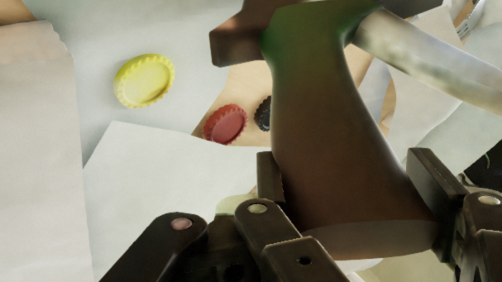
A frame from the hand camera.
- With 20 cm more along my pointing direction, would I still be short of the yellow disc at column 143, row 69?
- no
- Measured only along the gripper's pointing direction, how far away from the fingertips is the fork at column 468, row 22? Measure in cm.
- About 25 cm.
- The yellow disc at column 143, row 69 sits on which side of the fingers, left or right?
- I'd say left.
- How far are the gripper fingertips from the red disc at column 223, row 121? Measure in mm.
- 152 mm away.
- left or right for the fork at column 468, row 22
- Hmm, right.
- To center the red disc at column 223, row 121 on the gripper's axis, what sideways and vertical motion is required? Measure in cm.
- The gripper should go 5 cm to the left and 3 cm down.
